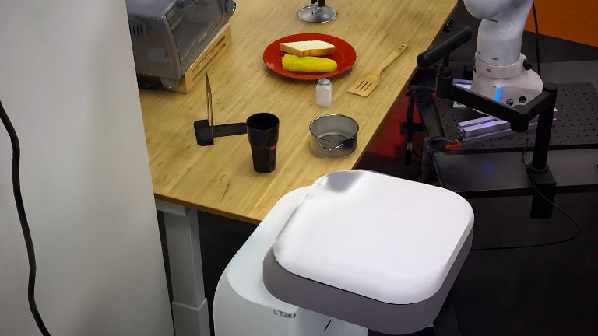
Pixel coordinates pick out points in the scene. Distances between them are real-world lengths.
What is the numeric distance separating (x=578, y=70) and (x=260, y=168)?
3.616 ft

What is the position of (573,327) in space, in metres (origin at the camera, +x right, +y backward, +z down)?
(0.840, -3.148, 0.490)

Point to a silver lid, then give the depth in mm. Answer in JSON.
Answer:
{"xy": [307, 13], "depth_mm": 3081}

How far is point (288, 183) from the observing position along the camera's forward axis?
239.9 centimetres

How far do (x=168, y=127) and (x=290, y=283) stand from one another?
1.091 meters

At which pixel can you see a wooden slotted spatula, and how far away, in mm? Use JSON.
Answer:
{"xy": [361, 83], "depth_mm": 2754}

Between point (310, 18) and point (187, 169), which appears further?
point (310, 18)

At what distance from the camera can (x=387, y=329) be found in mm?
1554

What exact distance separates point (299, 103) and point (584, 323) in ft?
3.908

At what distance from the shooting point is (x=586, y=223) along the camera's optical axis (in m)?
3.558

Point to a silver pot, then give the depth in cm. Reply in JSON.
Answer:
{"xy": [324, 138], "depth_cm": 254.5}

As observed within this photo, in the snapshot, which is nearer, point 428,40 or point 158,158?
point 158,158

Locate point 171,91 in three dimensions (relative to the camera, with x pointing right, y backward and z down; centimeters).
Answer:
(-33.9, -273.5, -20.4)

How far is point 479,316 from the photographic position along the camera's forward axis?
3.198m

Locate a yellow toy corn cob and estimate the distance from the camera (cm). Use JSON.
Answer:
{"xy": [332, 64], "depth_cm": 278.4}

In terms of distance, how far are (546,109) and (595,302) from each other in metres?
1.040

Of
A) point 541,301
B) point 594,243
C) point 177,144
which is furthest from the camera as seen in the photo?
point 594,243

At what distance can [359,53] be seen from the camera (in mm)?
2894

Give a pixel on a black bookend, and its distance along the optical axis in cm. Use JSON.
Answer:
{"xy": [200, 127], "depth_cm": 259.4}

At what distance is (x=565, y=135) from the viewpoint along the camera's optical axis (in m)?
2.680

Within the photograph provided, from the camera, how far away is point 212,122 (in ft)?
8.573

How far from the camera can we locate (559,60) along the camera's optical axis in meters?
4.482

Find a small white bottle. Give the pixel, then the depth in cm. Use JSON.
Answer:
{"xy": [321, 96], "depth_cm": 265.0}
